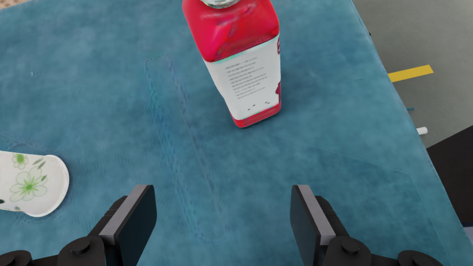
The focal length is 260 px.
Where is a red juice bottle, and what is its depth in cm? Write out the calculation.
Position in the image: (235, 39)
Edges: (206, 66), (279, 37)
Size in the image = sqrt((279 - 206)^2 + (66 - 37)^2) = 79 px
Real size: about 5.6 cm
Distance from the camera = focal length * real size / size in the image = 260 * 5.6 / 79 = 18.4 cm
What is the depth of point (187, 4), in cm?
17.1
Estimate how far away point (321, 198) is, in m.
0.11
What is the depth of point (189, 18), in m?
0.17
